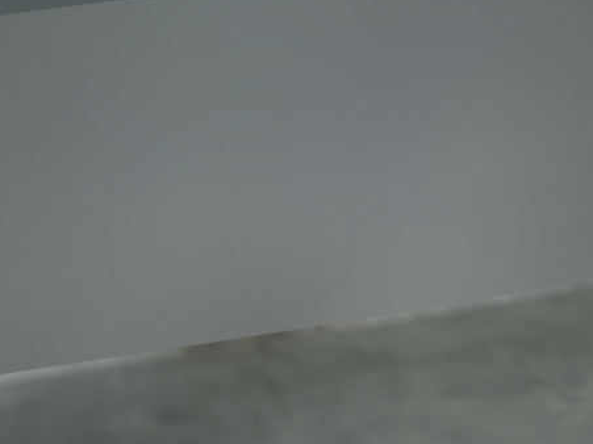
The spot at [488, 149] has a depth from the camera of 120 cm.
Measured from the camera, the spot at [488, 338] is 123 cm away.
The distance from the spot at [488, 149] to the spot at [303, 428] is 15 cm.
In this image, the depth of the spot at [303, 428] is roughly 118 cm.
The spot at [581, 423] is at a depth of 119 cm.
